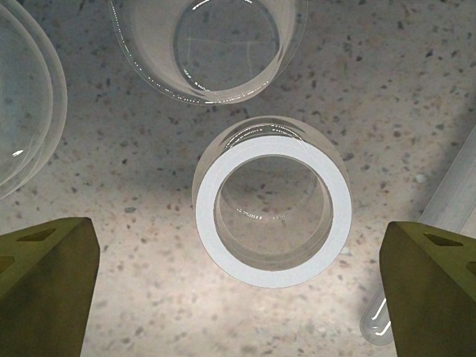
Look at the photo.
Measure the sideways offset of the clear cylindrical container located at 260,165 from the jaws. (Unit: inches)
=> right: 0.3 inches
Lateral offset, tool tip to the spot at pixel 466,13? (Unit: inches)
=> right: 3.3 inches
How far ahead of the fingertips, in the direction they point, is the clear cylindrical container located at 260,165? (Unit: inches)
=> 2.4 inches
